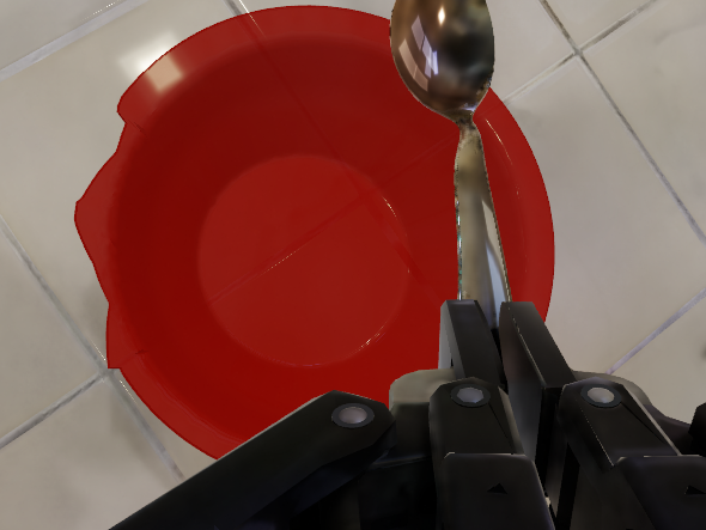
- What's the range from the camera to the metal spoon at (x=444, y=20)?
- 23.6 cm
- How far back from the lens is the spot at (x=568, y=333)?
- 32.3 cm
- is the spot at (x=516, y=93) closer than 13 cm to the camera
Write 1 for yes and 0 for no.
- 0
- Say which is nearer to the lens: the spot at (x=363, y=493) or the spot at (x=475, y=486).
- The spot at (x=475, y=486)
- Depth of the spot at (x=497, y=334) from the viewer?
- 17.0 cm
- i need the depth for the spot at (x=674, y=115)
- 34.7 cm
- What's the distance from my viewpoint to the spot at (x=612, y=467)?
- 10.7 cm
- How far from the spot at (x=363, y=493) is the metal spoon at (x=444, y=20)?
- 15.9 cm
